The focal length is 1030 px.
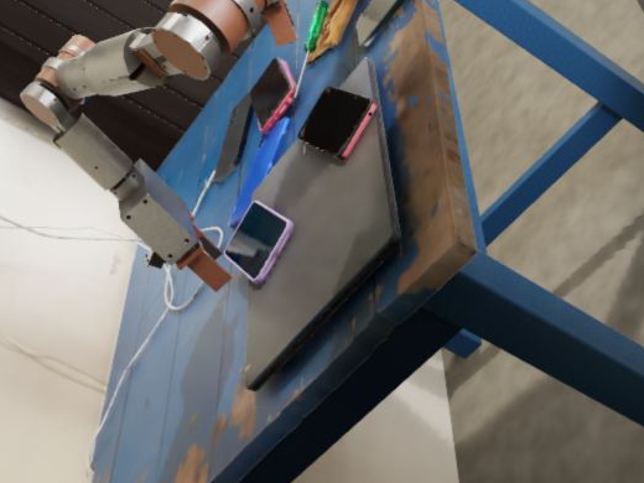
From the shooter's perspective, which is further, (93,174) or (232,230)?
(232,230)

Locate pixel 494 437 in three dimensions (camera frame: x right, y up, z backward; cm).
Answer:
(33.5, -38.1, -200.2)

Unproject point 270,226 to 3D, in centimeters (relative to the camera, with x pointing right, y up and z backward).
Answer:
(-6.1, 1.8, -122.1)

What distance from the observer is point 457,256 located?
90.2 centimetres

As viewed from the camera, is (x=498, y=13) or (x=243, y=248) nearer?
(x=243, y=248)

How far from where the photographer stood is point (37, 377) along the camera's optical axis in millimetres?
1565

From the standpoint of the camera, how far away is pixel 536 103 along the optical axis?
2471mm

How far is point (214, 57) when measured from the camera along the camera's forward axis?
933 millimetres

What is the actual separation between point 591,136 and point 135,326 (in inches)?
34.65

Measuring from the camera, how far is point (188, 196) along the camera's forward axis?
172.7 cm

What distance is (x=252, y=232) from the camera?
4.152 feet

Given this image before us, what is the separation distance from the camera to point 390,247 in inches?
38.19

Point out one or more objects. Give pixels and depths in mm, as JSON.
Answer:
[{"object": "black phone", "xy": [331, 119], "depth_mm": 1216}, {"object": "grey rectangular slab", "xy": [333, 222], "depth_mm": 1091}, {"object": "green handled screwdriver", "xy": [308, 47], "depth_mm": 1466}, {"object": "dark phone screen", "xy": [273, 79], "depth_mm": 1546}]

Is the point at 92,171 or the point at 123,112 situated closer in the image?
the point at 92,171

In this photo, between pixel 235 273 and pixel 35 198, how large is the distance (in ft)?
2.094

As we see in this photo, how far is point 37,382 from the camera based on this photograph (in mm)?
1559

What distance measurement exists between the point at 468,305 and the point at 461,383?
4.018 feet

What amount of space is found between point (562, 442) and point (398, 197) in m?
0.958
